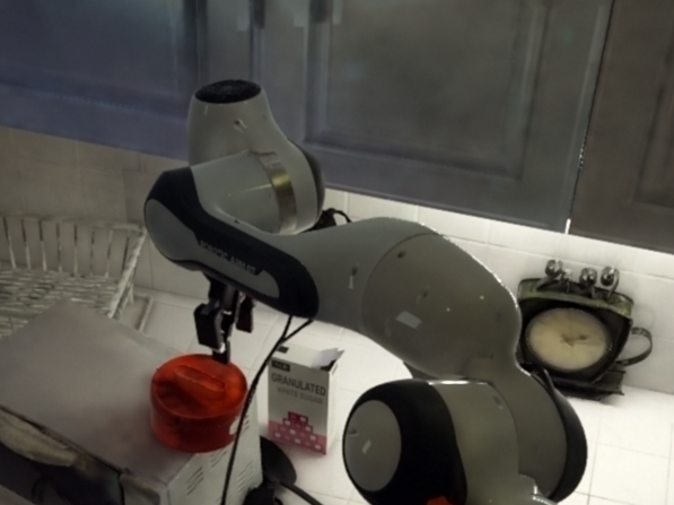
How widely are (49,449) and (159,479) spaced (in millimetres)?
151

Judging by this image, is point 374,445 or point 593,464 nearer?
point 374,445

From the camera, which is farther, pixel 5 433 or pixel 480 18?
pixel 5 433

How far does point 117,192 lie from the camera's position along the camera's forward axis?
1966 mm

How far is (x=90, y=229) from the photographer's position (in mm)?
2028

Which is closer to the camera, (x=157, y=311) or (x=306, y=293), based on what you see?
(x=306, y=293)

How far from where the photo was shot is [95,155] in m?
1.935

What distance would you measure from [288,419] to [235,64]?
0.580m

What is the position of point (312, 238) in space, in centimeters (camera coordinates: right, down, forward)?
(-2.2, -1.2, 104.9)

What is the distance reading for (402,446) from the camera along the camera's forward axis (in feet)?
2.841

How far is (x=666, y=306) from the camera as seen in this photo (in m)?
1.805

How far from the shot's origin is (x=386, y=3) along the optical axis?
4.293ft

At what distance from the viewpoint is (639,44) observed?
4.119 feet

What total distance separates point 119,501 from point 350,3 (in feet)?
2.192

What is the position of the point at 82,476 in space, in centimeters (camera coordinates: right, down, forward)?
(-32.0, 28.2, 151.0)

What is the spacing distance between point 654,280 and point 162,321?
801 millimetres

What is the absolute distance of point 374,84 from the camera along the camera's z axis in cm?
136.8

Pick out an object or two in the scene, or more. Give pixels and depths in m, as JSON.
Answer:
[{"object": "white dish rack", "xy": [31, 297], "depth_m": 2.030}, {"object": "red container", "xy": [197, 405], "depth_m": 1.478}, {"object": "green scale clock", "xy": [569, 348], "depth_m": 1.844}]
